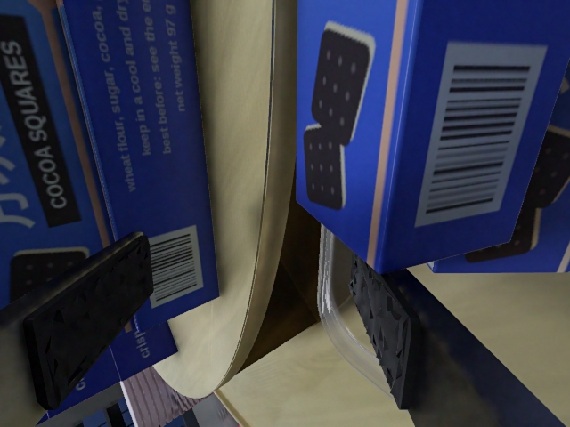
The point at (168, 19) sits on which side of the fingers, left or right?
Left
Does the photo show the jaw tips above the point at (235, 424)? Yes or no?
Yes
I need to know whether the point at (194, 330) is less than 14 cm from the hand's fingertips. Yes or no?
No
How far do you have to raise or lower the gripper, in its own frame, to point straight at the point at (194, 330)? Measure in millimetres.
Down by 111 mm
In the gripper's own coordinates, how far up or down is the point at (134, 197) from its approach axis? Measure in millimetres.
Up by 18 mm
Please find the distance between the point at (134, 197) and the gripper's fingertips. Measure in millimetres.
65 mm
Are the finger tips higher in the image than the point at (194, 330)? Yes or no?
Yes
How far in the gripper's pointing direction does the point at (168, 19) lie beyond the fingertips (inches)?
1.4 in
